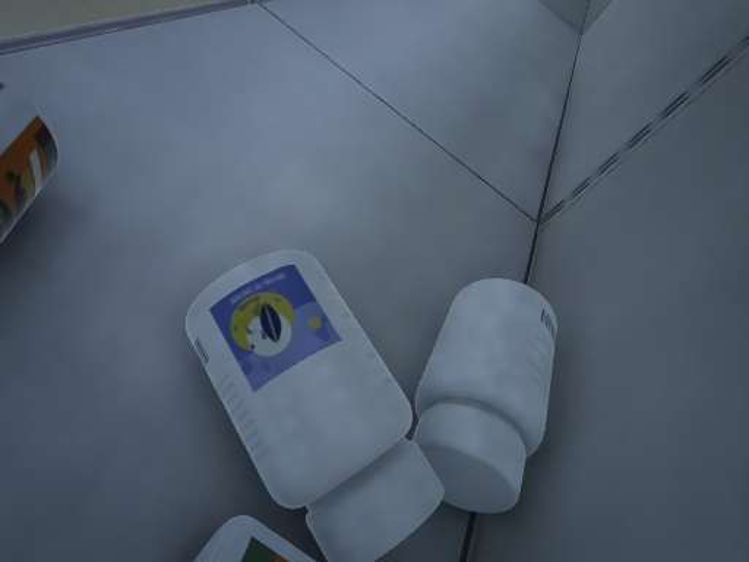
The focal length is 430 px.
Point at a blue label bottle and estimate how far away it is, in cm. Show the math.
Location: (291, 360)
Opposite edges: (226, 273), (361, 480)
Size in the image = √((361 − 226)² + (480 − 273)²) = 247 px
Actual size ≈ 6.9 cm
Distance = focal length × actual size ÷ size in the image = 430 × 6.9 ÷ 247 = 12.0 cm
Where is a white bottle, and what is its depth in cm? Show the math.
Location: (517, 321)
Opposite edges: (437, 339), (551, 380)
Size in the image = √((551 − 437)² + (380 − 339)²) = 121 px
Actual size ≈ 4.6 cm
Distance = focal length × actual size ÷ size in the image = 430 × 4.6 ÷ 121 = 16.3 cm
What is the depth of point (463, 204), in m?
0.30
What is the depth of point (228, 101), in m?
0.24
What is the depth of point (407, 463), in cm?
11.9
